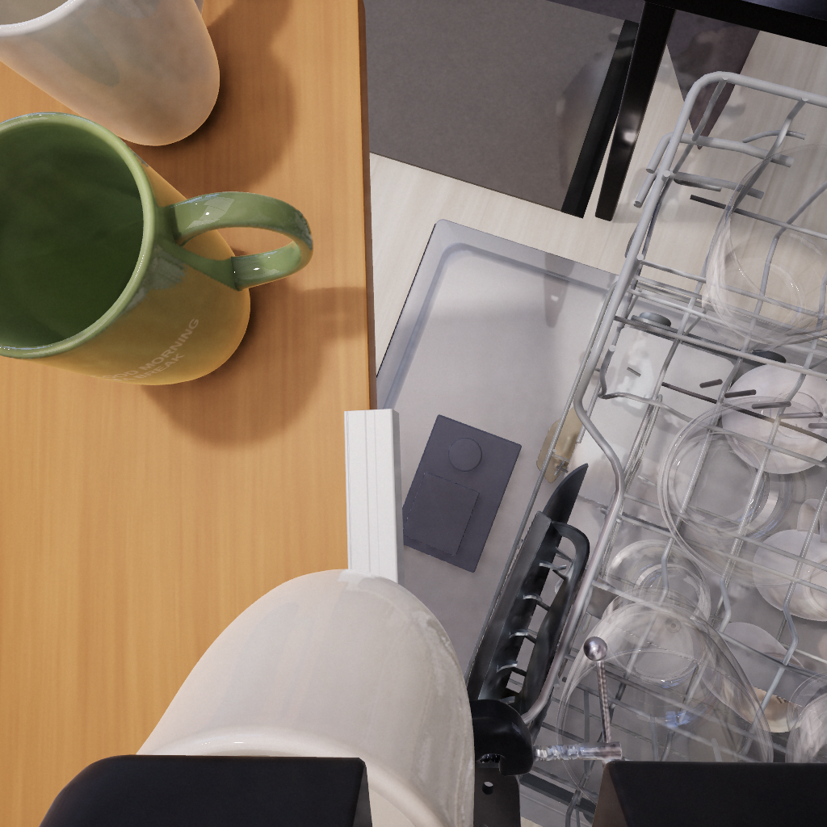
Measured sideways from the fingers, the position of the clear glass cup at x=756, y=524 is 18.7 centimetres to the right.
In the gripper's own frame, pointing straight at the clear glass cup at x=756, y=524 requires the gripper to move down.
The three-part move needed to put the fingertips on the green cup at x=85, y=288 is 15.9 centimetres to the left, 6.5 centimetres up and 21.4 centimetres forward.
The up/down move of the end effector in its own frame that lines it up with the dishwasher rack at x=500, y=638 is 12.0 centimetres down.
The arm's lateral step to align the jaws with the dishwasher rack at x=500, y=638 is 3.2 centimetres to the right.
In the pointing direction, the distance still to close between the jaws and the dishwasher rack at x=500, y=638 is 21.6 centimetres.
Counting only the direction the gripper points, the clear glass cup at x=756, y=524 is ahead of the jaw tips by 28.2 centimetres.
